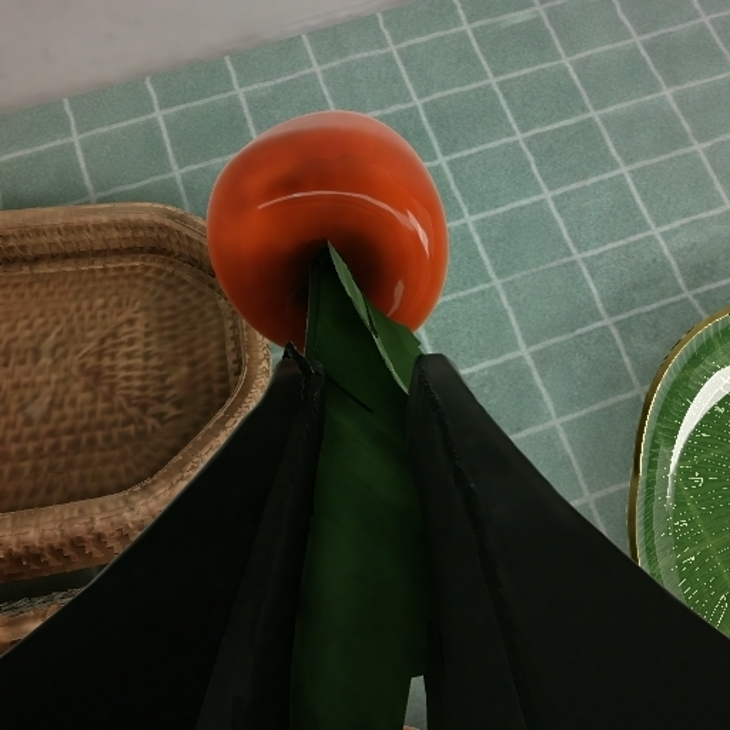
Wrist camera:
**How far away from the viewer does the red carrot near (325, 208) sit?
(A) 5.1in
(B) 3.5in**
B

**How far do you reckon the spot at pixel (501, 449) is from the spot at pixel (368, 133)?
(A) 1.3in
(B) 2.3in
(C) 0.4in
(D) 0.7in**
B

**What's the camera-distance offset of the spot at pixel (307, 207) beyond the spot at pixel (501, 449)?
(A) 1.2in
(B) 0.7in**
A

